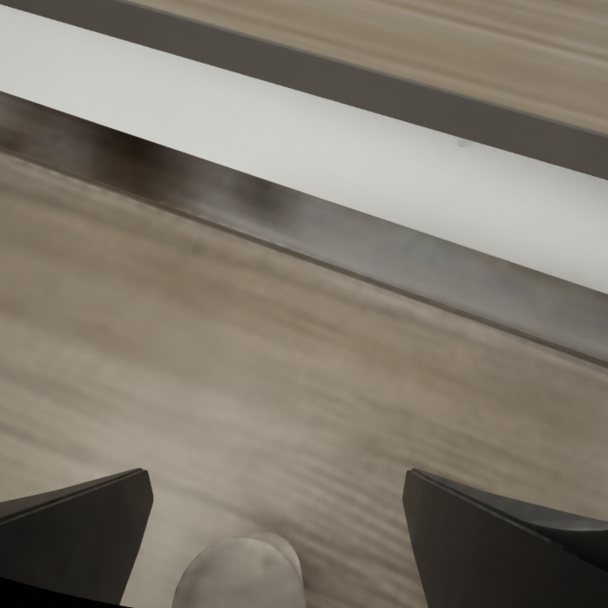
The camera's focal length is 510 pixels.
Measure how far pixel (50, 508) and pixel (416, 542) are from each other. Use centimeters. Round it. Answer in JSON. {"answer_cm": 8}
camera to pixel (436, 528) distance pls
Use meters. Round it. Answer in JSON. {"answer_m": 0.10}
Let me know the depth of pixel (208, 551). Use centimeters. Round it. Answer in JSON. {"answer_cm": 11}
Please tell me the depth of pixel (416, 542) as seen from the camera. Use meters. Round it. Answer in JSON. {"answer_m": 0.12}
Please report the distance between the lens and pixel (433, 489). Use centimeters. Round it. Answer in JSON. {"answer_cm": 10}
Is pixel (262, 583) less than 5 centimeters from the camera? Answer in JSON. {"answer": false}
